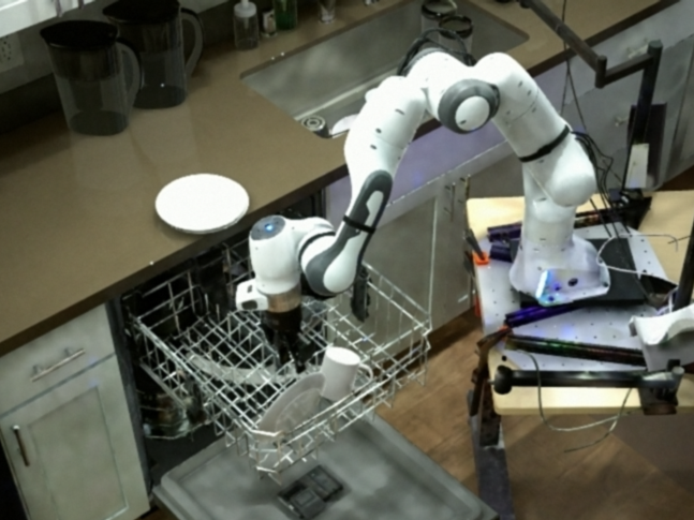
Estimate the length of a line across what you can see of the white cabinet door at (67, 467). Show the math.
Real span: about 30.7 cm
Endpoints: (18, 485), (136, 444)
Span in the image = sqrt((136 - 18)^2 + (485 - 444)^2) = 125 px
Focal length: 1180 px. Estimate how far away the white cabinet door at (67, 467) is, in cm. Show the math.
Depth = focal length * real span / span in the image = 1180 * 30.7 / 125 = 289.8 cm
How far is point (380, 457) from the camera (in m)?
3.108
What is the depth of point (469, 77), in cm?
216.0
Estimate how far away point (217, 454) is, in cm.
312.8
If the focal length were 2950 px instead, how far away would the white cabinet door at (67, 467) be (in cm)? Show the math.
Depth = focal length * real span / span in the image = 2950 * 30.7 / 125 = 724.5 cm
